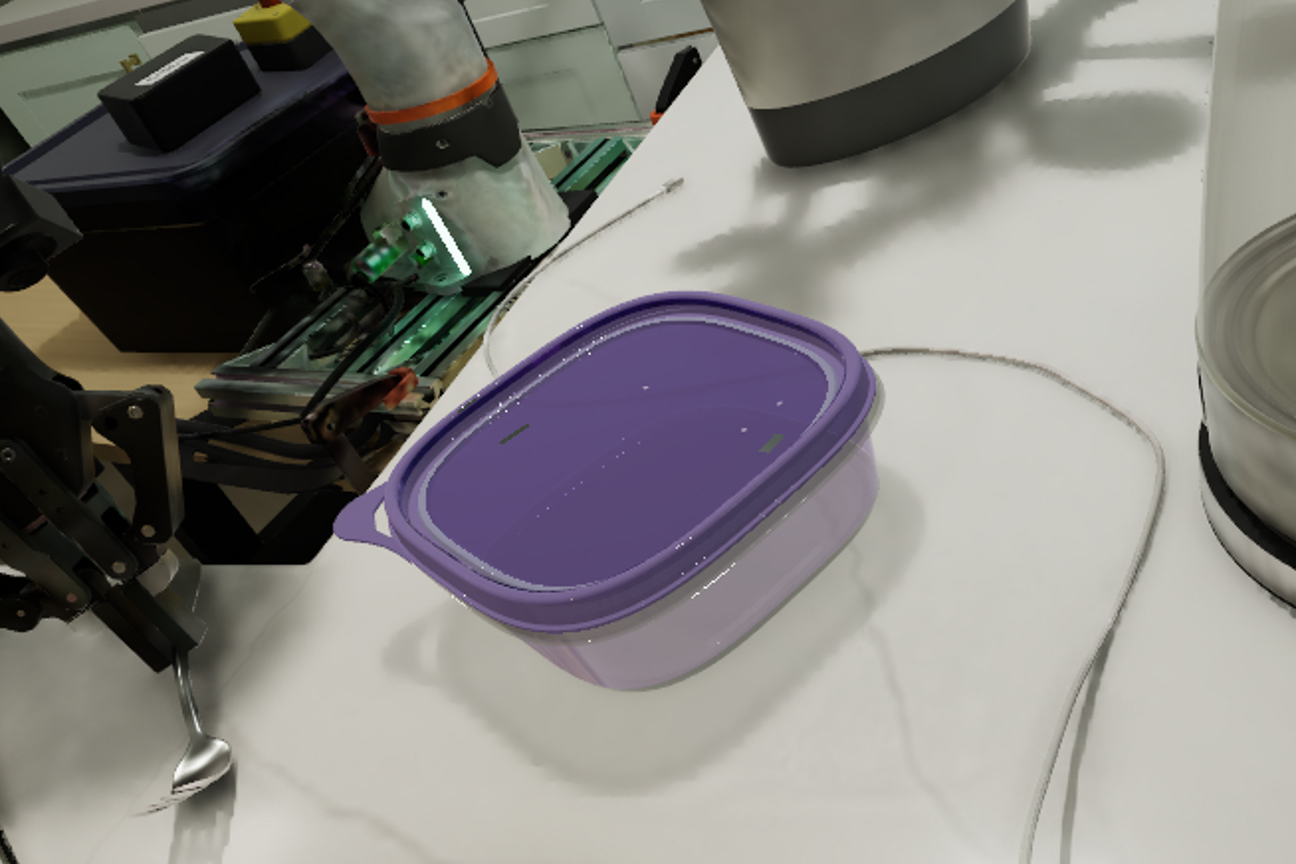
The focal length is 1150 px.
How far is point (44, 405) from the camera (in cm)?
43.3
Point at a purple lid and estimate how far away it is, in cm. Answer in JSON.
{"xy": [633, 524], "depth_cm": 38.7}
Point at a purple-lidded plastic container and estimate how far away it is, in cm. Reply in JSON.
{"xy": [775, 553], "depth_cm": 39.6}
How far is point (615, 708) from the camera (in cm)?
40.4
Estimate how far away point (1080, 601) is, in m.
0.381
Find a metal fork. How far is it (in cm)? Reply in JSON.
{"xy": [203, 754], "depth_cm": 44.0}
